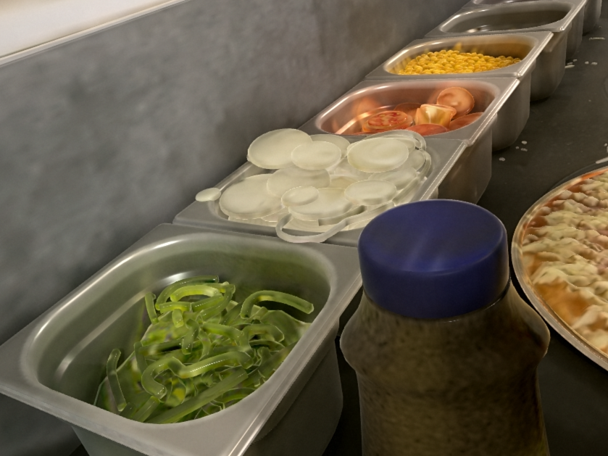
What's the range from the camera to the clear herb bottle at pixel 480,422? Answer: Depth: 24.0 cm.
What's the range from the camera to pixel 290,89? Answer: Depth: 55.5 cm.
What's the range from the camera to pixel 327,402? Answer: Depth: 33.3 cm.
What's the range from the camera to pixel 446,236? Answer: Depth: 21.9 cm.
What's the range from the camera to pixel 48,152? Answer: Depth: 34.8 cm.
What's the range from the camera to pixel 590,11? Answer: Depth: 97.1 cm.
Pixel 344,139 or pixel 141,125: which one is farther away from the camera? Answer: That's pixel 344,139.
